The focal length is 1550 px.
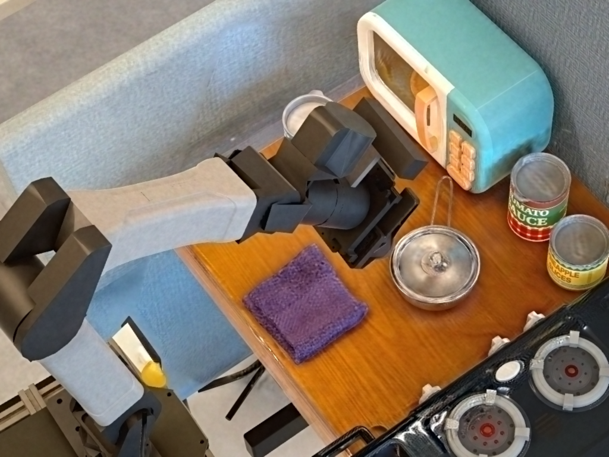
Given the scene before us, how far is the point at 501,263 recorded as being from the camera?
68.26 inches

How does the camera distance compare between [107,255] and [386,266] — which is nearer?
[107,255]

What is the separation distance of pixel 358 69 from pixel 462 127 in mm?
339

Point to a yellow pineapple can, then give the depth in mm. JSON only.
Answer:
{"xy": [587, 237], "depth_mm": 1687}

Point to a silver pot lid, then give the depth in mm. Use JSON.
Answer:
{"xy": [432, 271], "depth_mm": 1698}

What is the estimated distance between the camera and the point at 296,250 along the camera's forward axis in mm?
1761

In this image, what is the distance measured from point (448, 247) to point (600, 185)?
0.646 feet

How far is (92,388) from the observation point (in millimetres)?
1442

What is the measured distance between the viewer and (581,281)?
1689 mm

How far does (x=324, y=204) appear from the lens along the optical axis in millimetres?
1494

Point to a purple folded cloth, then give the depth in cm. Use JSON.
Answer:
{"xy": [310, 282], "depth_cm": 172.5}

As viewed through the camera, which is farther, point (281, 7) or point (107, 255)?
point (281, 7)

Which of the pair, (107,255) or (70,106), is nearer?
(107,255)

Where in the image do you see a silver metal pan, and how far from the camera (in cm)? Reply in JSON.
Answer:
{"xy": [417, 303], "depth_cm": 169.6}

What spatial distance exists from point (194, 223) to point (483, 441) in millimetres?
414

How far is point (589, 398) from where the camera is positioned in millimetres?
1588

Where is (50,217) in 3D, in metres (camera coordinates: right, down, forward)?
(-0.211, -0.009, 1.285)

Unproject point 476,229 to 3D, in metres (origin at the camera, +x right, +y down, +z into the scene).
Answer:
(0.196, 0.001, 1.759)

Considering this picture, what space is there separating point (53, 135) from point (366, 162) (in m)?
0.420

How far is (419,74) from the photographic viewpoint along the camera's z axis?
1.704m

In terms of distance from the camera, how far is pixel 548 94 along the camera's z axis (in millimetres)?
1693
